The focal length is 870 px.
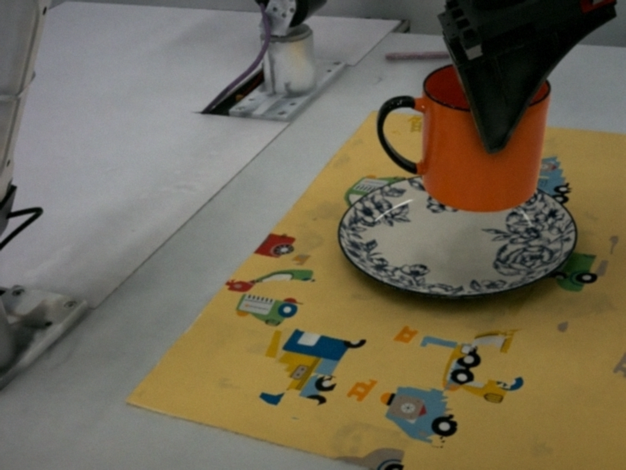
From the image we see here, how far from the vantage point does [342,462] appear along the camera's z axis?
0.600 meters

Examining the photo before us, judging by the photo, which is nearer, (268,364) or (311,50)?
(268,364)

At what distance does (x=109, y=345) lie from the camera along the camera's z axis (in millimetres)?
735

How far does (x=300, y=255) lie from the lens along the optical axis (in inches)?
32.57

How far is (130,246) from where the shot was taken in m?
0.867

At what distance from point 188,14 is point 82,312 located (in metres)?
0.873

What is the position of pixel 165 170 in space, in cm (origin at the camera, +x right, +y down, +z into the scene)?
(-17.0, -7.4, 100.4)

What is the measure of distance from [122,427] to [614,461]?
0.349 m

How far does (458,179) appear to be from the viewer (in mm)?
622

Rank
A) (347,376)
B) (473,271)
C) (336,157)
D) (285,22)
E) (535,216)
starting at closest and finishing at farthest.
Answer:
(347,376)
(473,271)
(535,216)
(336,157)
(285,22)

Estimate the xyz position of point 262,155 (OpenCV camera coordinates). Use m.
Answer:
(-0.060, -0.093, 1.022)

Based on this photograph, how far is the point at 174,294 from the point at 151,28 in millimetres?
803

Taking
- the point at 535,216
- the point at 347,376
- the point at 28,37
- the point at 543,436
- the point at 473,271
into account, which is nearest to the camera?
the point at 28,37

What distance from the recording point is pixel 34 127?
1145mm

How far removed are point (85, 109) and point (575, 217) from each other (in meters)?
0.676

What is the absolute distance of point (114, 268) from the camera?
0.833m

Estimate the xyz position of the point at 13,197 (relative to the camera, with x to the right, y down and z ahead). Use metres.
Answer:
(-0.230, -0.029, 0.668)

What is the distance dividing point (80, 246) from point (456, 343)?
397 millimetres

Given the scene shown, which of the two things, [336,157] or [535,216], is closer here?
[535,216]

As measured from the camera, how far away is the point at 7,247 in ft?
2.901

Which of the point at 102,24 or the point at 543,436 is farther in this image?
the point at 102,24

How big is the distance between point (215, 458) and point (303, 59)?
0.649 m

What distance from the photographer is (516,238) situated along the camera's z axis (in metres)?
0.809
